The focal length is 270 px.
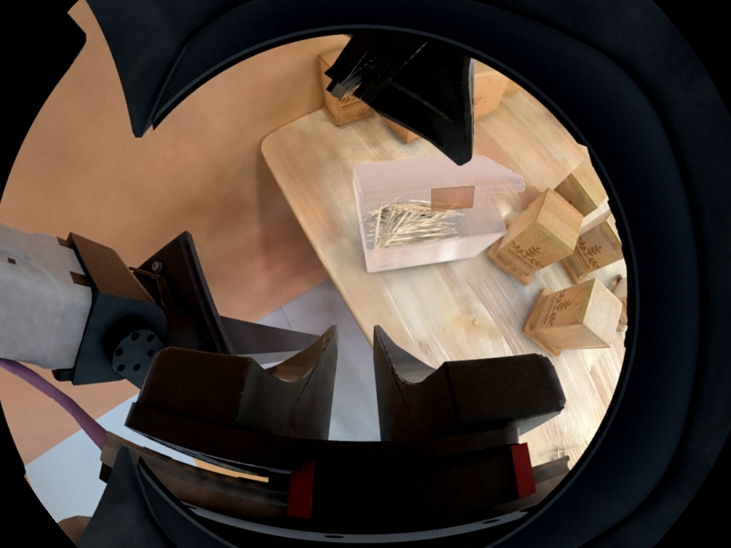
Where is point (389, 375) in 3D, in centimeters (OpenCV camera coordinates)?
(0.8, 3.4, 8.7)

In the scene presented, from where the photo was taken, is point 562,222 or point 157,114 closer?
point 157,114

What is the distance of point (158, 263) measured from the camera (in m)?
0.23

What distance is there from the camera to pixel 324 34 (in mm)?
11

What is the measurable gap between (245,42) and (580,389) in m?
0.36

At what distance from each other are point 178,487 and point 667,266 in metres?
0.06

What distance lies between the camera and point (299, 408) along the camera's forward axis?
2.51 inches

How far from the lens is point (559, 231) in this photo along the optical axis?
176 millimetres

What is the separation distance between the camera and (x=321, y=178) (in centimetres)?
28.6

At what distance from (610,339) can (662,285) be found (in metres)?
0.24

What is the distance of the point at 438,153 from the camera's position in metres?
0.29

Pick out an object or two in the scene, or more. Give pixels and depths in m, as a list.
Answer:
- wooden holder (512, 270): 0.249 m

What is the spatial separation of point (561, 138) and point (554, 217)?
0.26 metres

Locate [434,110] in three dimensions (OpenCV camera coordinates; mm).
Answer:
(40, -95, 136)

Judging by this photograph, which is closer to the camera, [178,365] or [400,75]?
[178,365]

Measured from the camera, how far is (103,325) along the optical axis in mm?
92

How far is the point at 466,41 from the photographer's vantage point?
1.1 cm

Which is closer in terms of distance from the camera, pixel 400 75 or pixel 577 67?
pixel 577 67
